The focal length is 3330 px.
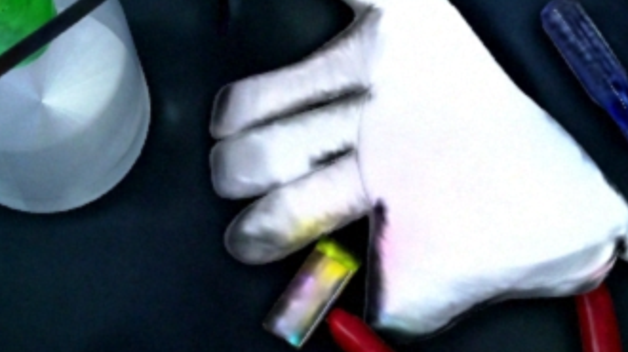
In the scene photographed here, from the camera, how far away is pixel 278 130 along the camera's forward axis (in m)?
1.04

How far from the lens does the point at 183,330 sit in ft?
3.41

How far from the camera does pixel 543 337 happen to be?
3.391 feet

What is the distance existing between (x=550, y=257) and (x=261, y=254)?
0.09 meters

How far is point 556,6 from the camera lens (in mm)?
1047

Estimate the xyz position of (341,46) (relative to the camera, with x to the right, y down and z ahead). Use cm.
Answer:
(0.9, -4.1, 105.3)

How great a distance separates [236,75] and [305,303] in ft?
0.26

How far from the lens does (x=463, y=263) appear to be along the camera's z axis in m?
1.03

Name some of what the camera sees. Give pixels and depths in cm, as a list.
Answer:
- white glove (427, 111): 104.4 cm
- blue screwdriver (566, 14): 104.5 cm

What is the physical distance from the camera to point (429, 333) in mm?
1028

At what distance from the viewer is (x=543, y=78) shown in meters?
1.06

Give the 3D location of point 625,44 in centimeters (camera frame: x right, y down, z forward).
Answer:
(9.9, -4.2, 105.8)

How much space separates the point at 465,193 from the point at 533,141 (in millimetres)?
27

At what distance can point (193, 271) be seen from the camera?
104.3 centimetres

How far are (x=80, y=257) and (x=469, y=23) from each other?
0.473 feet
